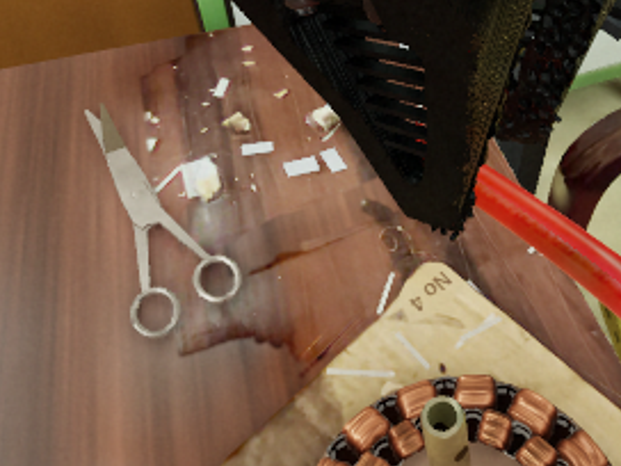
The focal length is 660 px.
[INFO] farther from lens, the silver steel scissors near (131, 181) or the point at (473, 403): The silver steel scissors near (131, 181).
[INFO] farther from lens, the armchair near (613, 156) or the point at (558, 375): The armchair near (613, 156).
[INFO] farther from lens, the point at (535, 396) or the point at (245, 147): The point at (245, 147).
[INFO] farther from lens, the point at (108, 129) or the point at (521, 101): The point at (108, 129).
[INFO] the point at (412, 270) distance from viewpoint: 14.7 inches.
